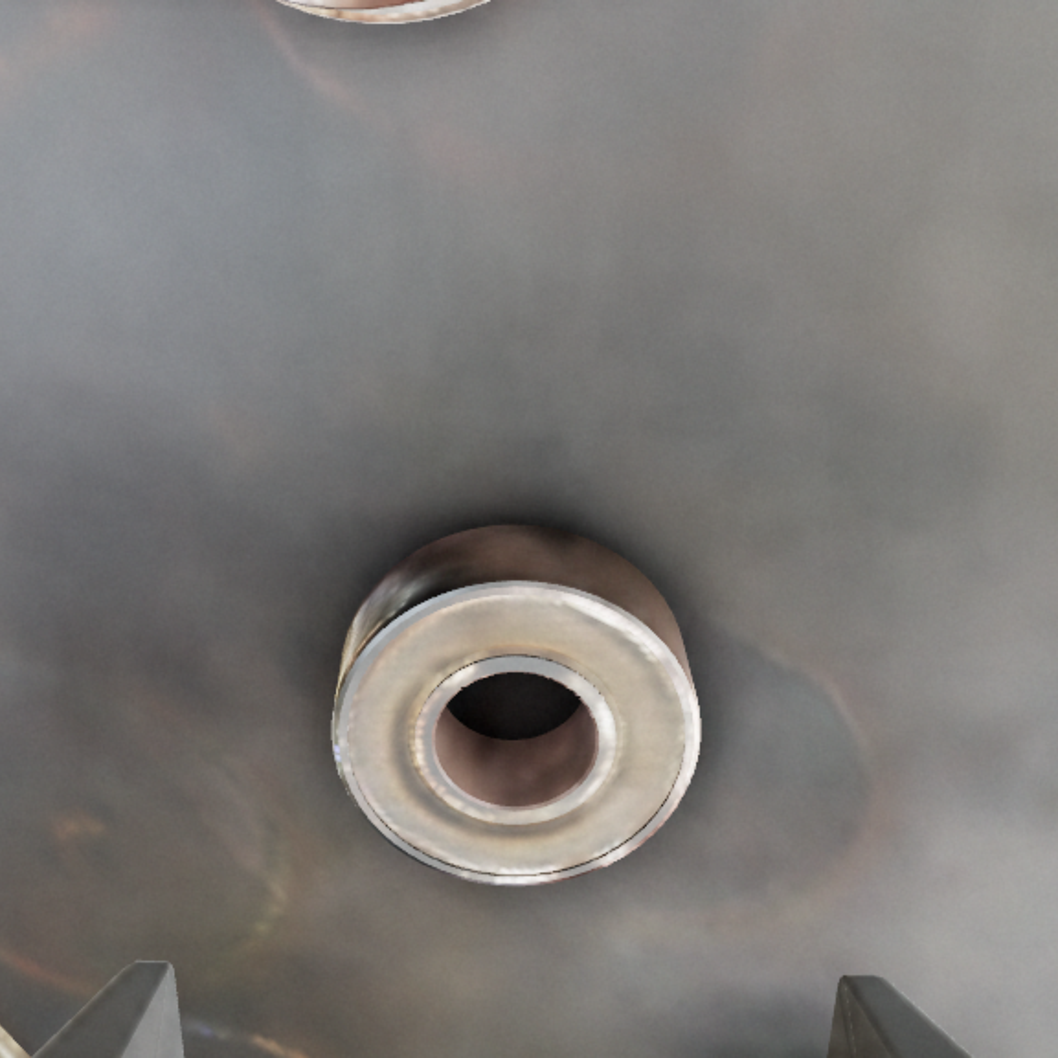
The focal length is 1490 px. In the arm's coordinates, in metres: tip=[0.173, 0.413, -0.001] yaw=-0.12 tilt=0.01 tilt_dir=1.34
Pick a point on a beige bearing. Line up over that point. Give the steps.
Beige bearing: at (603, 752)
Going straight down, the gripper lands at: (494, 684)
Offset right in the picture ~ 0.010 m
Offset up in the picture ~ 0.000 m
Picture right, in the arm's axes = (cos(yaw), sin(yaw)) = (cos(-0.12), sin(-0.12)) = (0.993, -0.120)
Picture up, in the arm's axes = (-sin(yaw), cos(yaw)) = (0.120, 0.993)
Move = offset right * picture right + offset up * picture up = 0.010 * (0.993, -0.120) + 0.000 * (0.120, 0.993) = (0.010, -0.001) m
New position = tip + move = (0.173, 0.413) + (0.010, -0.001) = (0.183, 0.412) m
Distance to move = sqrt(0.010**2 + (-0.001)**2) = 0.010 m
Lined up already (within 0.02 m)? 0.010 < 0.02, so yes
